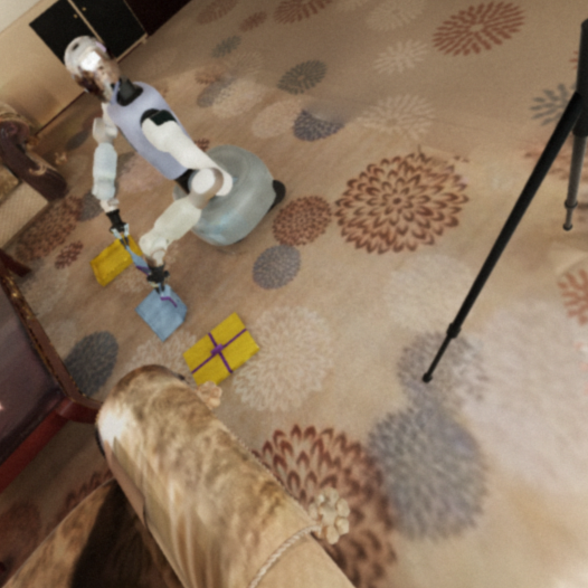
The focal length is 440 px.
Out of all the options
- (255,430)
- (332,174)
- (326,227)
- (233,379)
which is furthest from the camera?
(332,174)

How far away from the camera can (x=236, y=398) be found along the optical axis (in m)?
1.813

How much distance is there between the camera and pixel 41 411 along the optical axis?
1577 mm

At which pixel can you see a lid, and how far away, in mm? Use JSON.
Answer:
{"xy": [210, 351], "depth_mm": 1921}

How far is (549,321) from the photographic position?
4.872 feet

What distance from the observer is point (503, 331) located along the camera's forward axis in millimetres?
1528

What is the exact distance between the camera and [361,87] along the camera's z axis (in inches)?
98.94

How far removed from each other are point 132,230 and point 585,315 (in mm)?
2341

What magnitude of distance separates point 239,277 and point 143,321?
55.1 centimetres

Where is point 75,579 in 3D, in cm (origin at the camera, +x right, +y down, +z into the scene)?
(-55.3, 71.4, 118.2)

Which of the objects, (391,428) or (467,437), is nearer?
(467,437)

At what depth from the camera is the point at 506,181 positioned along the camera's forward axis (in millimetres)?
1811

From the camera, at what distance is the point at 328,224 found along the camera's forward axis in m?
2.083

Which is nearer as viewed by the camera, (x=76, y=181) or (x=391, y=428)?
(x=391, y=428)

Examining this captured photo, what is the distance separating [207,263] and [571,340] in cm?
160.6

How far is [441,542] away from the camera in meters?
1.319

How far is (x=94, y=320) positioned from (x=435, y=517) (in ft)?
6.194

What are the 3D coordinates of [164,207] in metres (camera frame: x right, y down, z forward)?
(-0.796, -0.540, 2.677)
